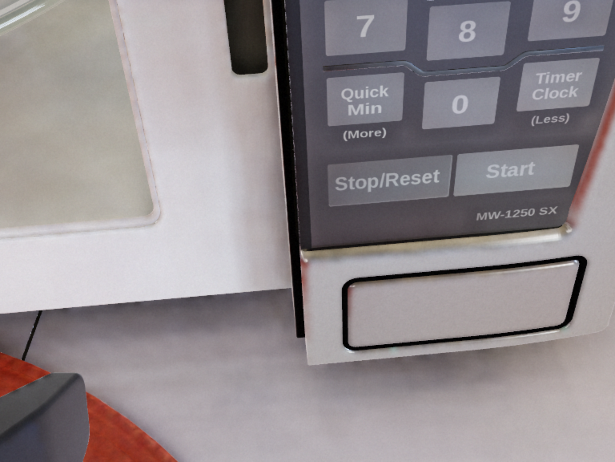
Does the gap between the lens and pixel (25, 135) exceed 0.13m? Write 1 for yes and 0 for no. 1
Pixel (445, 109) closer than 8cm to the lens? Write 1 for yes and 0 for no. 0
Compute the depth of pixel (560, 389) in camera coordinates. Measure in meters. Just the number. 0.249
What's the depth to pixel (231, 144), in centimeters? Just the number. 21.0
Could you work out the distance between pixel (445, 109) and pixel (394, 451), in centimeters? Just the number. 11.0
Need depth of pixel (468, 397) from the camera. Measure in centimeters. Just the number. 24.8
